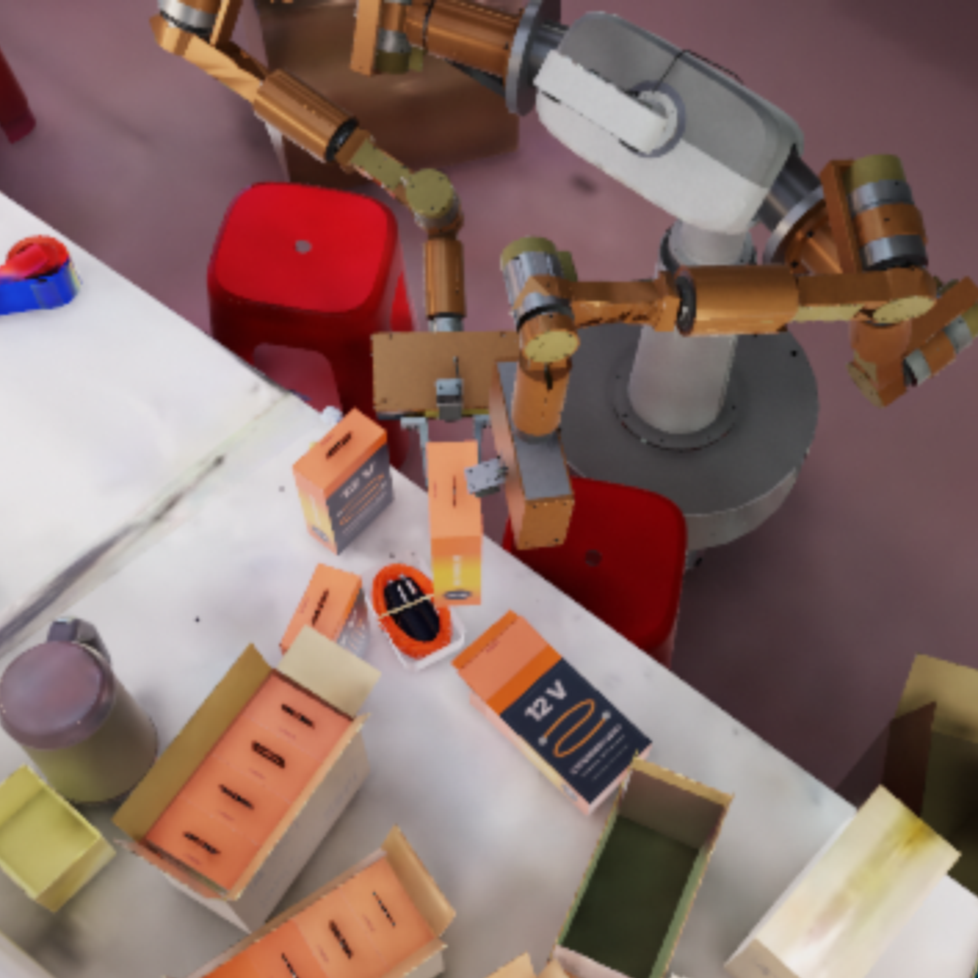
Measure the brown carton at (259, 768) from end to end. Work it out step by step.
Real span ≈ 29.8 cm
Edges: (176, 886), (344, 649)
Span in pixels = sqrt((344 - 176)^2 + (886 - 649)^2) = 291 px
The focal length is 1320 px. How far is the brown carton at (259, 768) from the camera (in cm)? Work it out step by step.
Depth = focal length * real span / span in pixels = 1320 * 29.8 / 291 = 135.2 cm
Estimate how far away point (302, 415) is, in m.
1.836
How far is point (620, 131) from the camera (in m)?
1.425
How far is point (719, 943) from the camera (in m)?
1.564
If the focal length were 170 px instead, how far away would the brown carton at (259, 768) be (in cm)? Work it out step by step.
Depth = focal length * real span / span in pixels = 170 * 29.8 / 291 = 17.4 cm
